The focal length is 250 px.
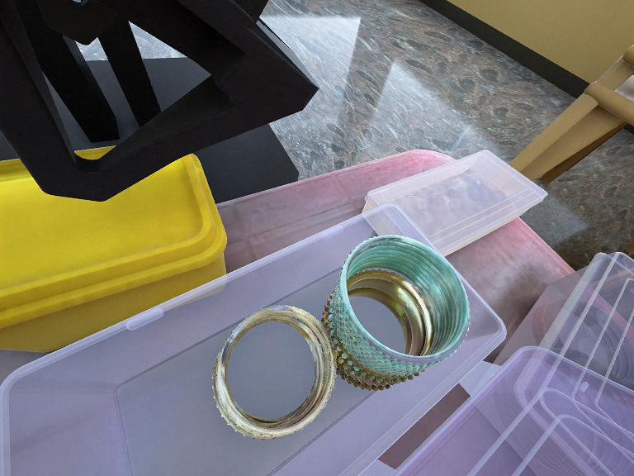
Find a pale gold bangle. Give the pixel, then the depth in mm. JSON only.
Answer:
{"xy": [313, 337], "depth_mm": 158}

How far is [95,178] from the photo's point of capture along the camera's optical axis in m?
0.073

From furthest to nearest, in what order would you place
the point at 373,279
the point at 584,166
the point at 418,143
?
the point at 584,166
the point at 418,143
the point at 373,279

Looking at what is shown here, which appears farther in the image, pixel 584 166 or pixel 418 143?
pixel 584 166

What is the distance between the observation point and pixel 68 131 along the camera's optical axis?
517mm

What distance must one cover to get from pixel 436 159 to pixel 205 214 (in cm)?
28.9

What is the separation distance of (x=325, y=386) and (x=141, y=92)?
0.604m

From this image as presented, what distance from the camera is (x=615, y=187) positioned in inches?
47.24

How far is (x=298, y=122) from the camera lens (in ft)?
3.490

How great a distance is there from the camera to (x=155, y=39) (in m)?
1.243

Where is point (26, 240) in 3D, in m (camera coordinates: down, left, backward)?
(0.001, 0.131, -0.113)

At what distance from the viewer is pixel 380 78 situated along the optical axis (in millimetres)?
1413

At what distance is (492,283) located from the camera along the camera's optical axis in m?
0.228

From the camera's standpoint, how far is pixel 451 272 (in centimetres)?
13.8

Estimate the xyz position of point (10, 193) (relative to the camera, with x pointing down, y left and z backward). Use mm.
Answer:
(-22, 152, -124)

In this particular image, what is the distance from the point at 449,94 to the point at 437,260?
1701 mm

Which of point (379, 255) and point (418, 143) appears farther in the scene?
point (418, 143)

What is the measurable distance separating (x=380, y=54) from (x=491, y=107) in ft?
2.454

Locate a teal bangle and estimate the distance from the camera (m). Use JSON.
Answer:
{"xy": [419, 269], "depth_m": 0.158}
